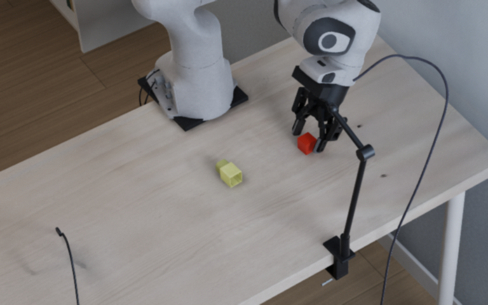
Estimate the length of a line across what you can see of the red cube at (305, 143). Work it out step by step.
Physical size: about 4.0 cm
Edges: (300, 150), (312, 136)
Apparent size = sqrt((312 - 300)^2 + (150 - 136)^2) = 18 px
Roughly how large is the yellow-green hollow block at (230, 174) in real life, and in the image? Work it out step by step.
Physical size: about 6.3 cm
Edges: (217, 162), (239, 182)
Apparent size = sqrt((239 - 217)^2 + (182 - 162)^2) = 30 px
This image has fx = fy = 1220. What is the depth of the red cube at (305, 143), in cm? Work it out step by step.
Distance from the camera = focal length * physical size / apparent size = 1220 * 4.0 / 18 = 271.1 cm
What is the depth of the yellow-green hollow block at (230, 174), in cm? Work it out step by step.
Distance from the camera = focal length * physical size / apparent size = 1220 * 6.3 / 30 = 256.2 cm
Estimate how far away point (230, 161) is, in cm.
263.0
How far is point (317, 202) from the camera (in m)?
2.533
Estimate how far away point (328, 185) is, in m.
2.566
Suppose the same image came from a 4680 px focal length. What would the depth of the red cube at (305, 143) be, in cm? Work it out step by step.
Distance from the camera = focal length * physical size / apparent size = 4680 * 4.0 / 18 = 1040.0 cm
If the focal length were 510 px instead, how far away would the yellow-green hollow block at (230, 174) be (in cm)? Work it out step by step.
Distance from the camera = focal length * physical size / apparent size = 510 * 6.3 / 30 = 107.1 cm
